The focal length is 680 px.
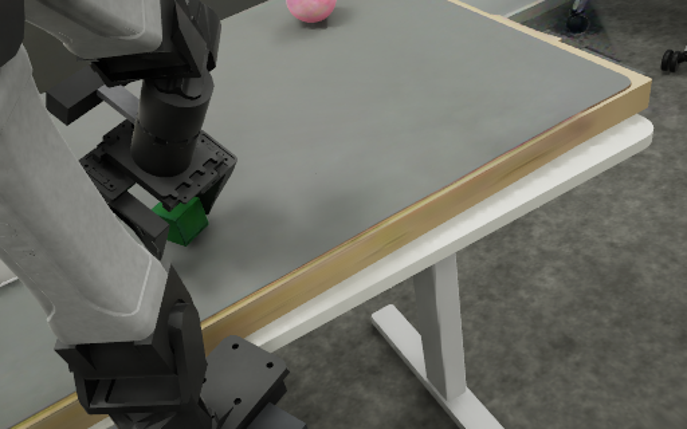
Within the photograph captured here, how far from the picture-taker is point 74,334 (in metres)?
0.423

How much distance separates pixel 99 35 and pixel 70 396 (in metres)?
0.328

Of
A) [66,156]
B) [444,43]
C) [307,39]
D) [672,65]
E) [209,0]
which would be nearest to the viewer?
[66,156]

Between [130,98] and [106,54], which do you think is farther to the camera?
[130,98]

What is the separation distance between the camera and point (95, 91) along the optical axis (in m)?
0.617

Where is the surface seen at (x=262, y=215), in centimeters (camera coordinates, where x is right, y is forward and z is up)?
(-8.8, 74.2, -0.1)

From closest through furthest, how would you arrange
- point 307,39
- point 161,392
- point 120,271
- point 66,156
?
point 66,156 < point 120,271 < point 161,392 < point 307,39

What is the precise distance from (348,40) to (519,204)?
41.5 cm

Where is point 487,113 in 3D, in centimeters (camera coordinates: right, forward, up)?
(17.3, 81.8, 12.2)

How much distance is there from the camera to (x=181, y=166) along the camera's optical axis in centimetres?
62.8

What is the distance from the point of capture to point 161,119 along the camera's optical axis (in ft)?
1.849

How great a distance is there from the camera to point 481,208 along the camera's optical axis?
2.475 ft

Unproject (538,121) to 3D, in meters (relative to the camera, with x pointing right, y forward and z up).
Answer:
(0.226, 0.789, 0.108)

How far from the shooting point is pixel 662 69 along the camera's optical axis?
2174mm

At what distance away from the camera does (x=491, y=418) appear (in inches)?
52.39

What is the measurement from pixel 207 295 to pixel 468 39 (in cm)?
54.2

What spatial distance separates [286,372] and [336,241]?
167 mm

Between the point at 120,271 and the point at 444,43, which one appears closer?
the point at 120,271

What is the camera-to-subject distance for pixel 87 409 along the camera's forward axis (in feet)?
1.547

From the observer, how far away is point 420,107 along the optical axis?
2.794ft

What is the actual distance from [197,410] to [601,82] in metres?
0.616

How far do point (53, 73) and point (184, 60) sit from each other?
136.8 cm

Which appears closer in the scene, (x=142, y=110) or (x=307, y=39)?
(x=142, y=110)
